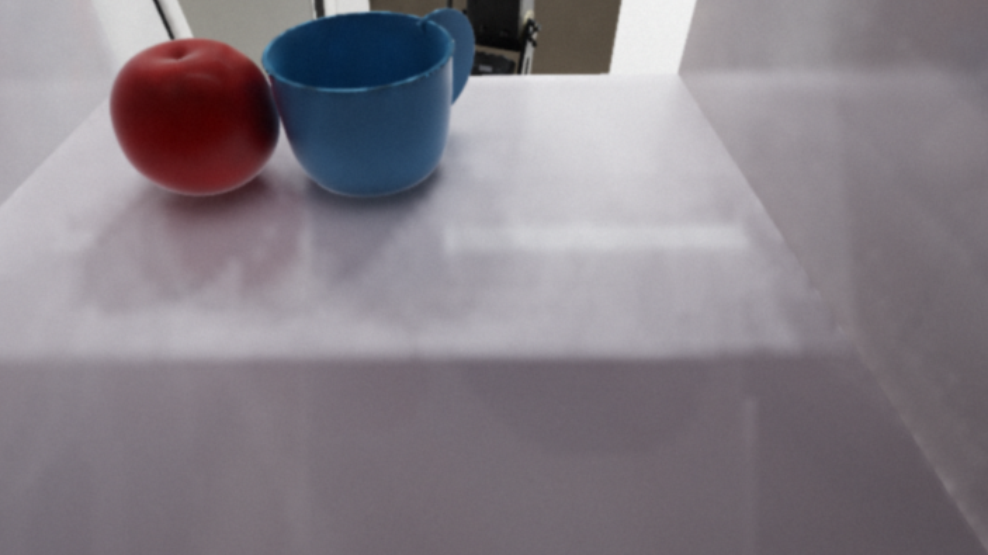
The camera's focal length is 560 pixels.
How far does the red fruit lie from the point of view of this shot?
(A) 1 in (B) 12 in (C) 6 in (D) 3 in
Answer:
C
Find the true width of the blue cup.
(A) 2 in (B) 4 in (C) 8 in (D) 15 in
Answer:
A
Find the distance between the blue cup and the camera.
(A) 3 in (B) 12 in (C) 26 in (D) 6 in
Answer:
D
